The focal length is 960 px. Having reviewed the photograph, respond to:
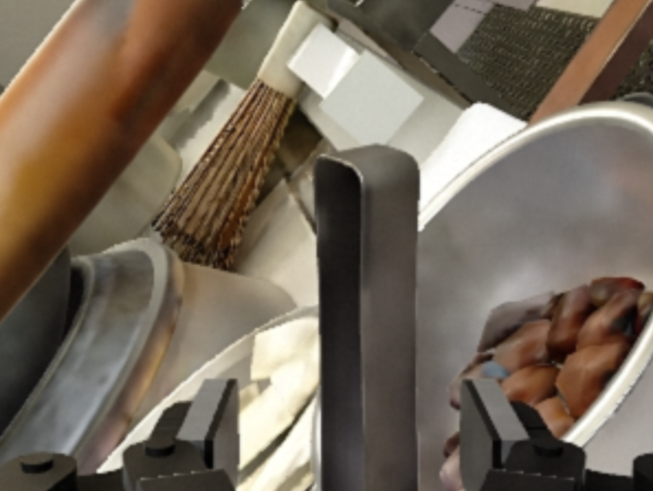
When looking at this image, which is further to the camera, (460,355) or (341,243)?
(460,355)

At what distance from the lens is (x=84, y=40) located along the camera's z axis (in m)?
0.215

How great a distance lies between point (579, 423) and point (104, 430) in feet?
1.302

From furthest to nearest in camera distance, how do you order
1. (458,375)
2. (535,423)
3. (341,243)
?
(458,375) → (341,243) → (535,423)

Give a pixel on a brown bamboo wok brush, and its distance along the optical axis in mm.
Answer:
[253,144], 915 mm

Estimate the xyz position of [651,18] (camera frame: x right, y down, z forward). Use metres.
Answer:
(0.141, -0.098, 0.410)

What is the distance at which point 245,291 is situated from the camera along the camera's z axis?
0.776 meters

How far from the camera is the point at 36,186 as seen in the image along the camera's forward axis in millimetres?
218

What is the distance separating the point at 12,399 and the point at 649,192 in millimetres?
447

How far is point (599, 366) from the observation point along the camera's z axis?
343 millimetres

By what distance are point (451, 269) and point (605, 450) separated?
0.155 metres

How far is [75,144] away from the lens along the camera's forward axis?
21.7cm

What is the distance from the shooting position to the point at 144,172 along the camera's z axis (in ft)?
3.668

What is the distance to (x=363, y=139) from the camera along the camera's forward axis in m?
0.685

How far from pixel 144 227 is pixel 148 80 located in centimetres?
92.1

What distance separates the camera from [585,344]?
36.0cm

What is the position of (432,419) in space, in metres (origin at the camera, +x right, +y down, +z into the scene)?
(0.044, 0.072, 0.402)
